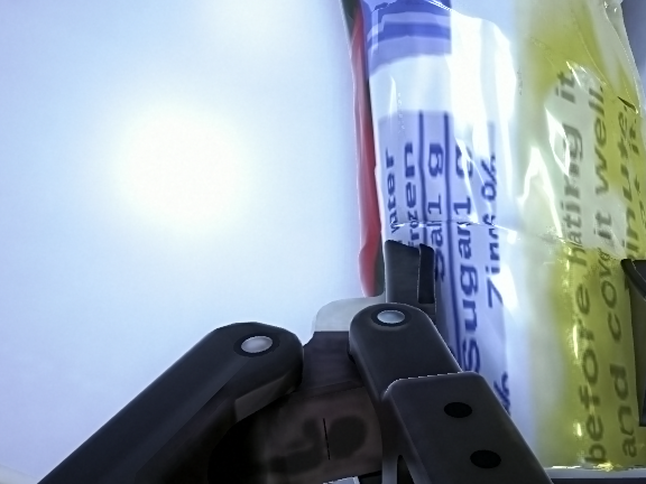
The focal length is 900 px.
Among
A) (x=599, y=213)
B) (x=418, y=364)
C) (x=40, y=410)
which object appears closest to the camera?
(x=418, y=364)

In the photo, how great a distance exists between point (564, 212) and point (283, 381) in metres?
0.058

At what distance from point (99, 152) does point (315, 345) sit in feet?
0.299

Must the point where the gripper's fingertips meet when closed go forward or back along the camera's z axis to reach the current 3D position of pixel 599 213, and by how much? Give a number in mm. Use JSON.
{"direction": "back", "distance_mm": 25}

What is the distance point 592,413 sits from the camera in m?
0.140

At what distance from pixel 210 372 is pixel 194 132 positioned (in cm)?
9.7

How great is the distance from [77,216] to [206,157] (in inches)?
1.21

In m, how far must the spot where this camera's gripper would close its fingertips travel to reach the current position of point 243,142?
0.065

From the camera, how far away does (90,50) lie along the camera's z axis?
205 mm

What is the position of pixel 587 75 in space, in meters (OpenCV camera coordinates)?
(0.045, -0.028, 0.151)

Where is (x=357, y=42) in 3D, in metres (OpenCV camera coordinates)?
(0.006, -0.038, 0.169)

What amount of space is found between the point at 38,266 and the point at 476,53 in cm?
10.4

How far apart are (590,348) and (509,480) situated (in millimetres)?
60

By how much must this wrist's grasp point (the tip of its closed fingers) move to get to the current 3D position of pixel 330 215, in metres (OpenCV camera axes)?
(-0.033, -0.011, 0.025)

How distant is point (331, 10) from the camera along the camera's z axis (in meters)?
0.206

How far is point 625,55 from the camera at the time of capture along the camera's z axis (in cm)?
15.9

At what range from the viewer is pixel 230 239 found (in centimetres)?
19.7

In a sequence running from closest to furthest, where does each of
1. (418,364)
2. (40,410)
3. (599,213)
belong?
(418,364), (599,213), (40,410)

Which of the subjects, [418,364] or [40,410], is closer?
[418,364]

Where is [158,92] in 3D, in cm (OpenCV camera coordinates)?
(-3.7, -3.3, 20.3)

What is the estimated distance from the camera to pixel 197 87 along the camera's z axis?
0.667 ft

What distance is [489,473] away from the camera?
0.087 m

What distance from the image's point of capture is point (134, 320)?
194mm

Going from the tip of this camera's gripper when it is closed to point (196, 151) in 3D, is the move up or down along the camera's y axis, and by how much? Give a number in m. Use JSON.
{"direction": "up", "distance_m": 0.025}

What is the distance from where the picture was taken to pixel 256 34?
20.5 centimetres

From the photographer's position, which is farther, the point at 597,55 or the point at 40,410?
the point at 40,410

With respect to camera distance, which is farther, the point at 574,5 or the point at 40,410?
the point at 40,410
